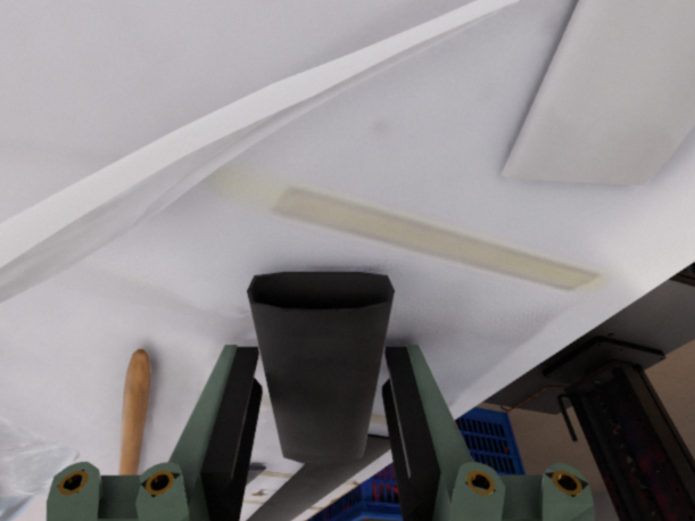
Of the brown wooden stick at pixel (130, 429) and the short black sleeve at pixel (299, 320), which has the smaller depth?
The short black sleeve.
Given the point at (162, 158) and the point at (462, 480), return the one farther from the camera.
The point at (462, 480).
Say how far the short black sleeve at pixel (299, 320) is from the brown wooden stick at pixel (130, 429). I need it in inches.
5.2 inches.
